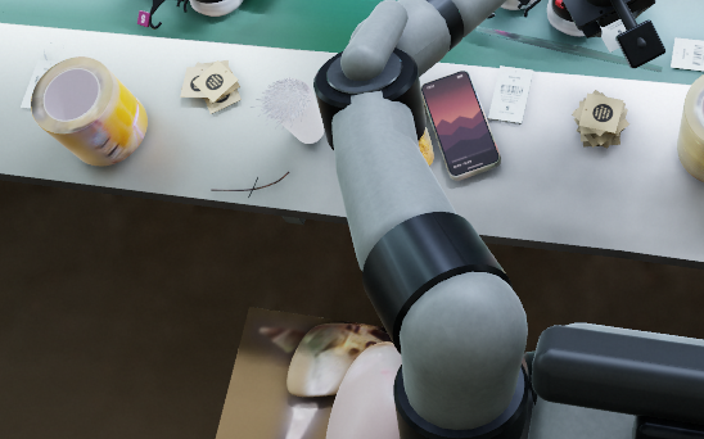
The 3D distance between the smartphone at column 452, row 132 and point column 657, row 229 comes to 0.29 meters.
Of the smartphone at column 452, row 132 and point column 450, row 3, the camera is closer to point column 450, row 3.
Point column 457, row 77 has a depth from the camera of 1.31 meters.
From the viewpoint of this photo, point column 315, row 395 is 1.41 meters away.
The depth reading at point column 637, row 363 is 0.52 meters.
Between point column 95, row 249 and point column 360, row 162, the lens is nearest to point column 360, row 162.
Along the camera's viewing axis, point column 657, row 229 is 1.19 meters out.
